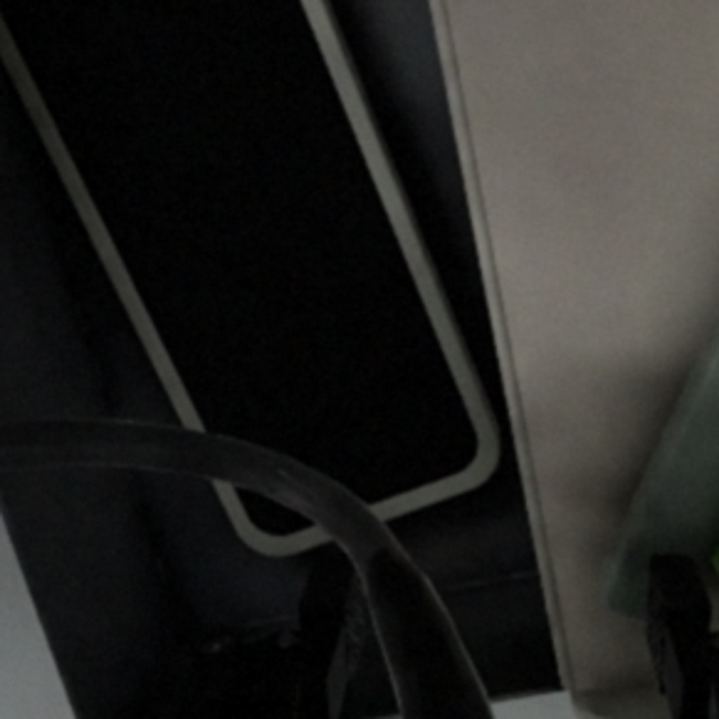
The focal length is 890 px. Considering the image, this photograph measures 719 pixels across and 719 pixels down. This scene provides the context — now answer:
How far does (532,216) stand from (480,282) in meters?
0.069

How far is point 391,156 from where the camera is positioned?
0.233m

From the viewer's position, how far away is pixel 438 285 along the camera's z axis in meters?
0.227

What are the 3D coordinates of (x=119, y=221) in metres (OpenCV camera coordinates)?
(-0.056, -0.034, 0.233)

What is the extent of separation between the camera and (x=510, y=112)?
0.165 metres

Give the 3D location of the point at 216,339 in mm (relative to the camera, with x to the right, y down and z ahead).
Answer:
(-34, -5, 236)

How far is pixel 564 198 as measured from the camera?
0.165 metres

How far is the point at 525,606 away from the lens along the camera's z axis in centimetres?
23.6

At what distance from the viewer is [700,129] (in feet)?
0.512

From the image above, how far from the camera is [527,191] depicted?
0.549 feet

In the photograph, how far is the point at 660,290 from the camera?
16.4cm

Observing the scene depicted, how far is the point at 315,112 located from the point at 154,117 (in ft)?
0.125

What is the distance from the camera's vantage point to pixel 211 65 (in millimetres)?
221

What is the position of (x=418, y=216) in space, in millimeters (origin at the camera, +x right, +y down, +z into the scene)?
(17, -37, 235)
